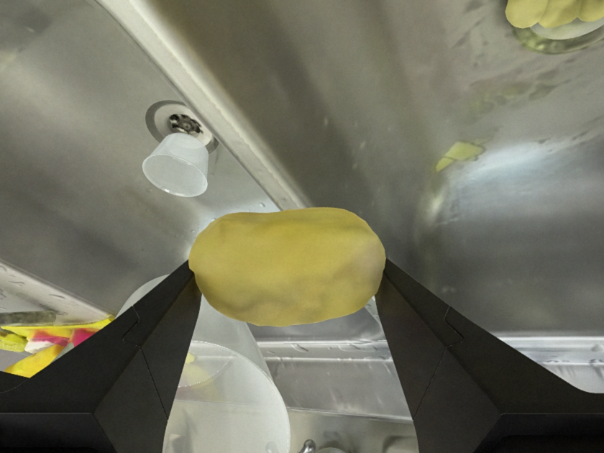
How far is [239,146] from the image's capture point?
0.20 m

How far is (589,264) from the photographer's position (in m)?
0.36

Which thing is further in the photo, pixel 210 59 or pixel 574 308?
pixel 574 308

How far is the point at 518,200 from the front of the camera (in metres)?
0.41

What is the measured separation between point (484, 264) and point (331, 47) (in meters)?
0.26

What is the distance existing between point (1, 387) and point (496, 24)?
37.5cm

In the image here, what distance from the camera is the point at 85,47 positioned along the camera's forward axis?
0.34m

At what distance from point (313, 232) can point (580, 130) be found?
340 millimetres

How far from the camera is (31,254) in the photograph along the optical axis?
1.318 feet

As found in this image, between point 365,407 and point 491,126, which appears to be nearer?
point 491,126

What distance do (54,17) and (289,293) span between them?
335mm

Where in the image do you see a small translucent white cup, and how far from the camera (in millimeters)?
[170,165], 446 millimeters

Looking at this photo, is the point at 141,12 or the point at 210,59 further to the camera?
the point at 210,59

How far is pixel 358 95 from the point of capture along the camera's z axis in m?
0.32

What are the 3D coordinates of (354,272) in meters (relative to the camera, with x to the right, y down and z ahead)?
(0.016, 0.015, 0.130)

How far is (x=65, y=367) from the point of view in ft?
0.28

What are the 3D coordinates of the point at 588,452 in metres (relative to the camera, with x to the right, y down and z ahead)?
(0.056, 0.044, 0.082)

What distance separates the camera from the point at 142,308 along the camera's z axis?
10.8cm

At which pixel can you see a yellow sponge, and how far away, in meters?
[13, 341], 0.588 meters
